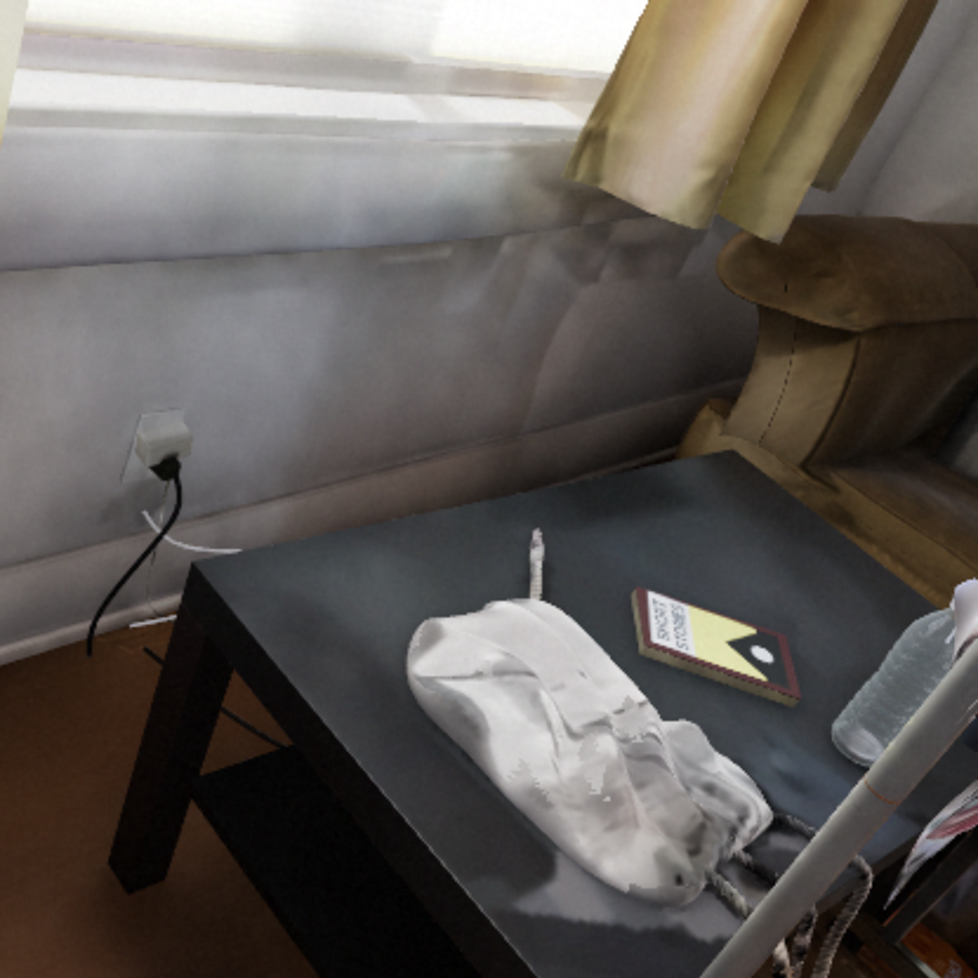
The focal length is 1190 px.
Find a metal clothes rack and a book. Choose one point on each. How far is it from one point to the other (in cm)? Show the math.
Metal clothes rack: at (941, 705), depth ≈ 69.2 cm
Book: at (677, 632), depth ≈ 124.8 cm
Difference in the image plane ≈ 3.1 cm
Depth difference = 124.8 − 69.2 = 55.6 cm
Distance = √(difference in the image plane² + depth difference²) = √(3.1² + 55.6²) = 55.7 cm
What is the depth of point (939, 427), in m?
2.11
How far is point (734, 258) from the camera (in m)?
1.72
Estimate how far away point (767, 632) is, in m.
1.30
